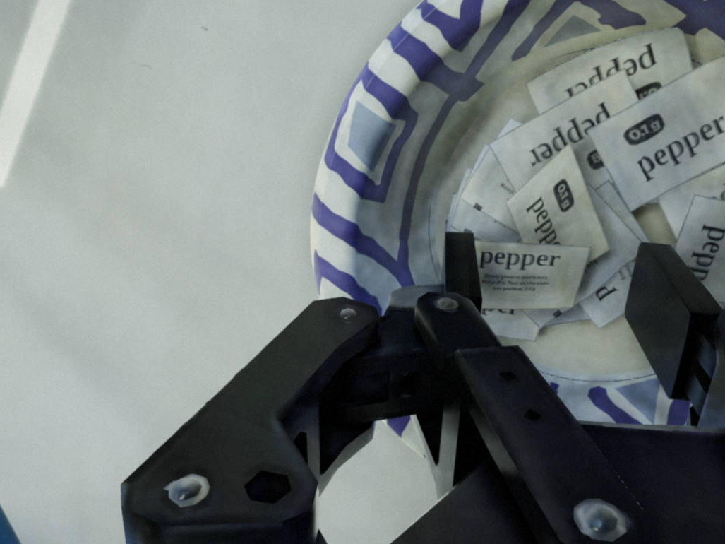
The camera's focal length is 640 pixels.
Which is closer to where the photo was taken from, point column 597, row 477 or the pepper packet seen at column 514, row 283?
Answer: point column 597, row 477
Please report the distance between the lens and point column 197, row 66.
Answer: 18.5 centimeters
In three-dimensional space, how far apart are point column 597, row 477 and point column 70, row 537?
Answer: 24.8 centimeters
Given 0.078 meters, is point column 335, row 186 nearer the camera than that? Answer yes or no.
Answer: no
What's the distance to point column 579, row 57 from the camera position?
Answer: 15.6 centimeters
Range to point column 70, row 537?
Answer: 26.1 centimeters
